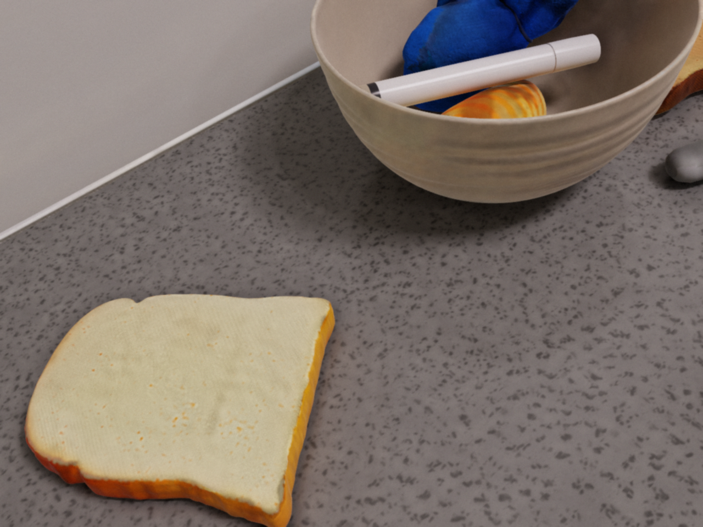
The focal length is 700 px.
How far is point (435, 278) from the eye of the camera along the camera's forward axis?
36.3 cm

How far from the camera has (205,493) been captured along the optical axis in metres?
0.284

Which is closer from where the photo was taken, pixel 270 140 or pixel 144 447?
pixel 144 447

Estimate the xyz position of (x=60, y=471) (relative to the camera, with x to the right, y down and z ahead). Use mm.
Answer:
(-124, 88, 298)

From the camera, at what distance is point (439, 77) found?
1.238 ft

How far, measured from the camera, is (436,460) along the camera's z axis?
298mm

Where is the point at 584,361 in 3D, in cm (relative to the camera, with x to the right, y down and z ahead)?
(10.7, 4.5, 32.1)

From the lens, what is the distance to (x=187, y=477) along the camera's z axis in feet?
0.934

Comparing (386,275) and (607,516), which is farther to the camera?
(386,275)

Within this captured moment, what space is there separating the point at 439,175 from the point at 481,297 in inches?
2.57

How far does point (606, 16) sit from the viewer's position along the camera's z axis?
412 mm

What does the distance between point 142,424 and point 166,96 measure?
224 millimetres

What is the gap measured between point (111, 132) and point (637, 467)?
1.125 feet

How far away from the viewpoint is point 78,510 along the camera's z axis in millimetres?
301

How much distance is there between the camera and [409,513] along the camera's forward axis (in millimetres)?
284

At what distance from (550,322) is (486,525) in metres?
0.105

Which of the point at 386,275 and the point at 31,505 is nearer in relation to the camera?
the point at 31,505
